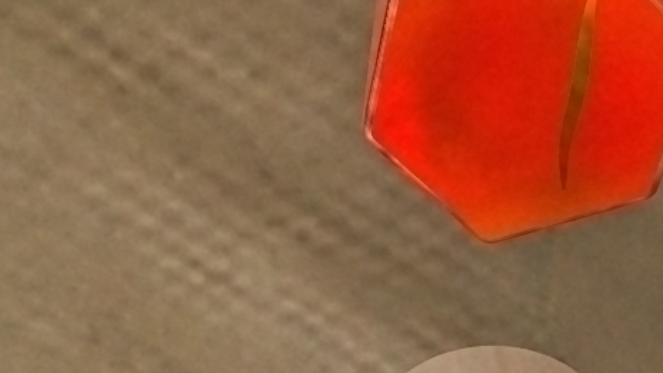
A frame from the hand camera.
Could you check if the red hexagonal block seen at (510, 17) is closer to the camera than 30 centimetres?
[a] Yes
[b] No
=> a
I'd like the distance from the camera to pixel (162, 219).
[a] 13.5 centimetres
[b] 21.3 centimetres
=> b
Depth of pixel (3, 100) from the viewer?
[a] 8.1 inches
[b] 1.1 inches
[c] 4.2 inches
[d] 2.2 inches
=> a
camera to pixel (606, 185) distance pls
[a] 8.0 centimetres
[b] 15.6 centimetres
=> b
